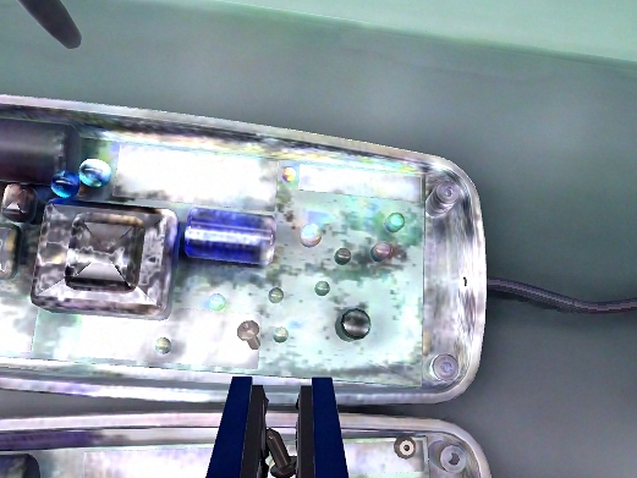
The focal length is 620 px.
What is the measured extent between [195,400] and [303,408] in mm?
52

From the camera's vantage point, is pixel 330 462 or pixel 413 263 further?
pixel 413 263

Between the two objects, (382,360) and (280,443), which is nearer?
(280,443)

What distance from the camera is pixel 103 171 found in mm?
150

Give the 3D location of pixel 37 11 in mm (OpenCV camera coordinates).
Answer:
(-38, -31, 83)

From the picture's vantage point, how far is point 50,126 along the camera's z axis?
0.150 m

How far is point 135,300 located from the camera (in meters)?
0.142

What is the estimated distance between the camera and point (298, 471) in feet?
0.305

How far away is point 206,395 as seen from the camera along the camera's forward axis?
150 mm

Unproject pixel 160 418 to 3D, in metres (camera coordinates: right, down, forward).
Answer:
(-0.038, 0.043, 0.147)

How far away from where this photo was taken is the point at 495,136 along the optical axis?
0.201m

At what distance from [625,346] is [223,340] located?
0.390 ft

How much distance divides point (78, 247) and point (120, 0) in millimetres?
106

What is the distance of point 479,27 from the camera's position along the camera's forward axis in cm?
22.9

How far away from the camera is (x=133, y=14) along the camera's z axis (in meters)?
0.206

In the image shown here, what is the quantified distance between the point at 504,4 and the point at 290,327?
15.0 centimetres

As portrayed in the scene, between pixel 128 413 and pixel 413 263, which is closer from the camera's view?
pixel 128 413
